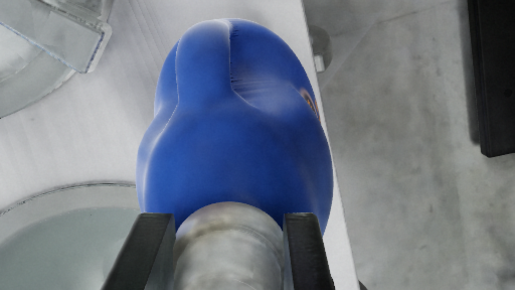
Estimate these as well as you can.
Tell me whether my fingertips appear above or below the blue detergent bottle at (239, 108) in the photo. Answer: below
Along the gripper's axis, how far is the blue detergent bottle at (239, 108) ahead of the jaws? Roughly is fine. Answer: approximately 2 centimetres
